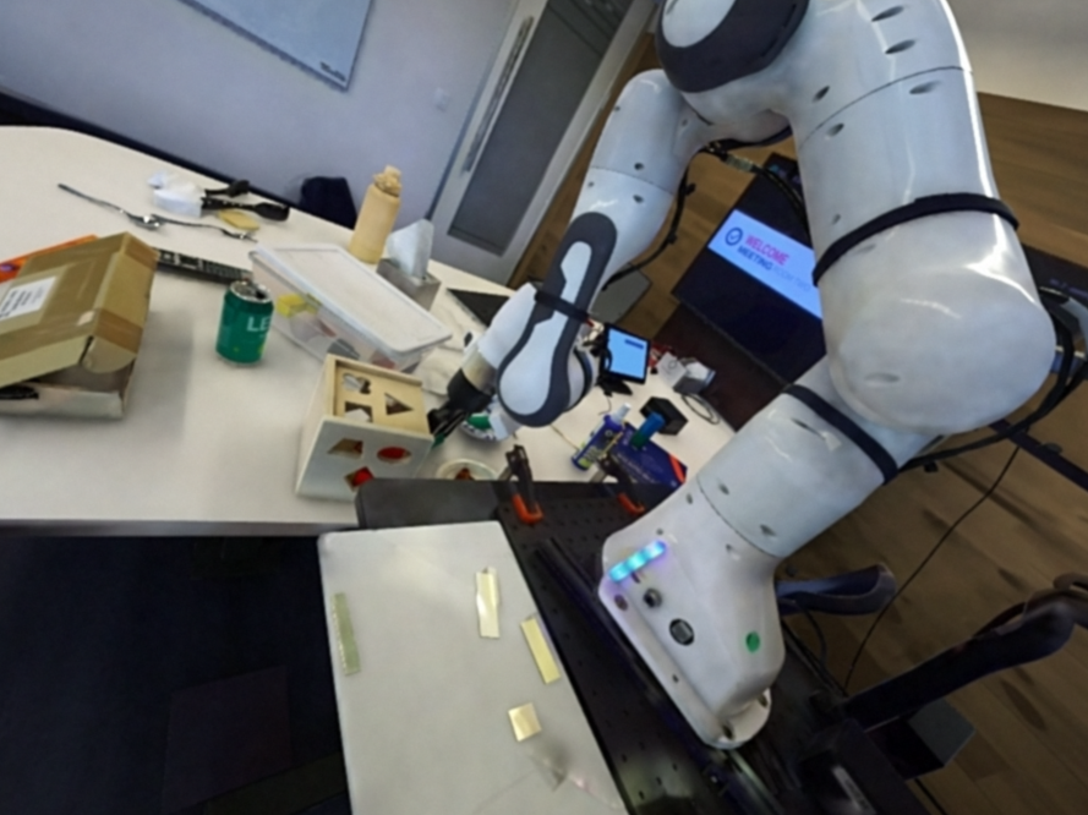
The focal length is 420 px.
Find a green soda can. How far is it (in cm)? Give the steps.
Pixel: (252, 299)
Edge pixels: (236, 363), (252, 282)
Span in the image = √((252 − 236)² + (363 − 282)²) = 83 px
Real span ≈ 12.9 cm
Depth = focal length × real span ÷ span in the image = 420 × 12.9 ÷ 83 = 65.3 cm
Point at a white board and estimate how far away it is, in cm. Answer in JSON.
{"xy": [481, 736], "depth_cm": 31.2}
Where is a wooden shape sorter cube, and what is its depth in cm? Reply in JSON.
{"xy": [328, 431], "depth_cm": 50.3}
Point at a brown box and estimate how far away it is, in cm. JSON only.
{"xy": [40, 322], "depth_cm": 46.2}
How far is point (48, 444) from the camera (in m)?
0.45
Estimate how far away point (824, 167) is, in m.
0.34
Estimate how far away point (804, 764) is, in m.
0.42
